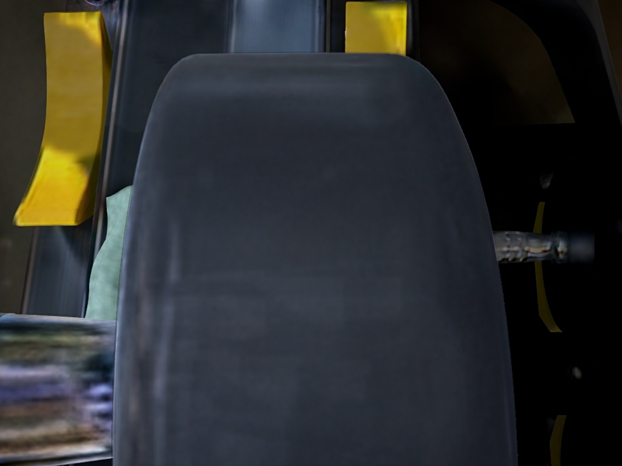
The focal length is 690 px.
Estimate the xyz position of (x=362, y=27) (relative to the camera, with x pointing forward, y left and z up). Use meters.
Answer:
(0.433, -0.032, 0.129)

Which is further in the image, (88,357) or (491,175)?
(491,175)

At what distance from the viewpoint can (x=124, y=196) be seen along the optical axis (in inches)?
15.40

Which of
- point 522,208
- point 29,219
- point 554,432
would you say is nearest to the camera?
point 29,219

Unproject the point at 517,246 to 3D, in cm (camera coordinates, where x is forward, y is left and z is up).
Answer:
(66.9, -20.0, -1.3)

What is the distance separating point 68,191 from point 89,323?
307 mm

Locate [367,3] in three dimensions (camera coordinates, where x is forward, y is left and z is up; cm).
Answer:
(43.2, -3.6, 14.4)

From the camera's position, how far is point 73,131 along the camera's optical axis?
1.459 feet

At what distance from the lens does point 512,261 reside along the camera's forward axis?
2.227 feet

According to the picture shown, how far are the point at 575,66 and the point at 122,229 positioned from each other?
16.24 inches

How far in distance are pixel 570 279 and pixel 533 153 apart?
0.215 m

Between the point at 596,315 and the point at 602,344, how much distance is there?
0.847 feet

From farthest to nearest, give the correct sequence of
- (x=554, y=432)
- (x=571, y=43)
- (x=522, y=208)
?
1. (x=522, y=208)
2. (x=554, y=432)
3. (x=571, y=43)

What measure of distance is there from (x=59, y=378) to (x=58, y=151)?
1.134ft

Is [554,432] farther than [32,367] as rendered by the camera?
Yes

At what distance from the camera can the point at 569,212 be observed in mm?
665

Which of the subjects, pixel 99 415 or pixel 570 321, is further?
pixel 570 321

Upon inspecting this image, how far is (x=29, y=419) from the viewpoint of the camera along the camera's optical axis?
12.2 cm

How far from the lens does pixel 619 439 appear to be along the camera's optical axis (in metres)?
0.556

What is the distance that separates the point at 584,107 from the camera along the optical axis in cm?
65.2

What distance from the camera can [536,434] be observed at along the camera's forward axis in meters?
0.696

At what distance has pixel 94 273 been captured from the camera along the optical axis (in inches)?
14.90

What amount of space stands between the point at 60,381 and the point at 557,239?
2.027 ft
